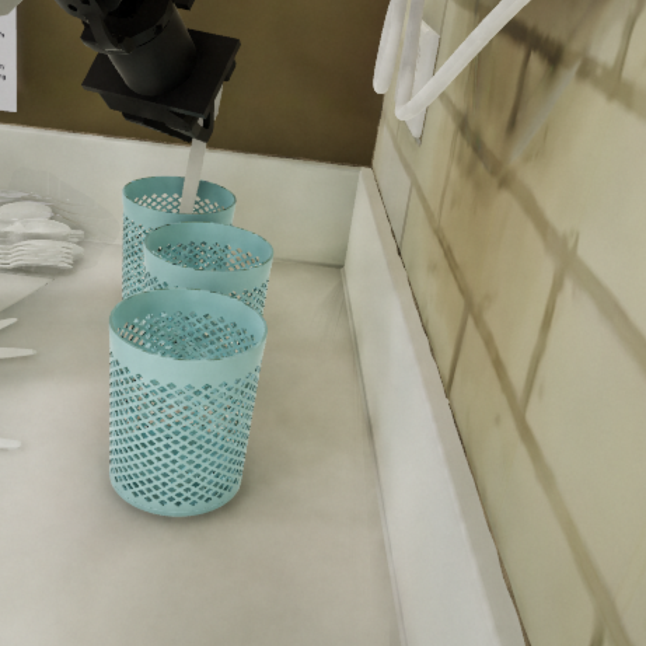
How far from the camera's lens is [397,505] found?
52.2 centimetres

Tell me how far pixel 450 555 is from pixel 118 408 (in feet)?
0.687

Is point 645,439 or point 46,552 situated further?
point 46,552

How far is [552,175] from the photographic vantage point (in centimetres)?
35.2

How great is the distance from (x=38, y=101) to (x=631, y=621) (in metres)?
0.731

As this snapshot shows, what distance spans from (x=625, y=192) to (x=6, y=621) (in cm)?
35.2

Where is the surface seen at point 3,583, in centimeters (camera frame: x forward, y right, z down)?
(45.6, -16.6, 13.5)

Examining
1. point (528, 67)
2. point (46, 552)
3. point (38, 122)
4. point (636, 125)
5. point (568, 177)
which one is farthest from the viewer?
point (38, 122)

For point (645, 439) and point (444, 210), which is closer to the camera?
point (645, 439)

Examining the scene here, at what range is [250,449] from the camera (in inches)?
23.34

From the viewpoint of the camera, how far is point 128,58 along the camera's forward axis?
571mm

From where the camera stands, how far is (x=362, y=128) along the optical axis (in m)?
0.845

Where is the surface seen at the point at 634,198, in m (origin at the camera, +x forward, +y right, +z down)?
(0.277, 0.098, -0.039)

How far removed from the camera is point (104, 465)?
554 mm

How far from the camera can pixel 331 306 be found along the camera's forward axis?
81.2 cm

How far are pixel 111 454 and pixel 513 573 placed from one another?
268 millimetres

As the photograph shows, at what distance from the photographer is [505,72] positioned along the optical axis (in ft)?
1.421
